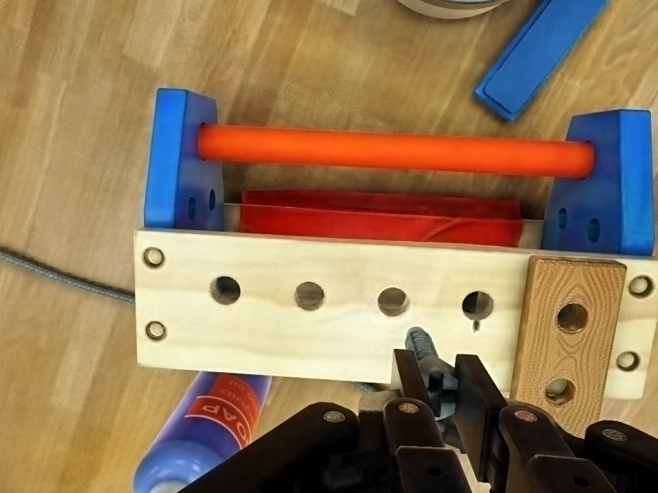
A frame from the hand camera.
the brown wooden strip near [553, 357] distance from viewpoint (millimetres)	228
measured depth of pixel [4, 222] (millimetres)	364
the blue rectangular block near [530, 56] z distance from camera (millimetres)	310
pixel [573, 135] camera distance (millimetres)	294
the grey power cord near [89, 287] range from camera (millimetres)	365
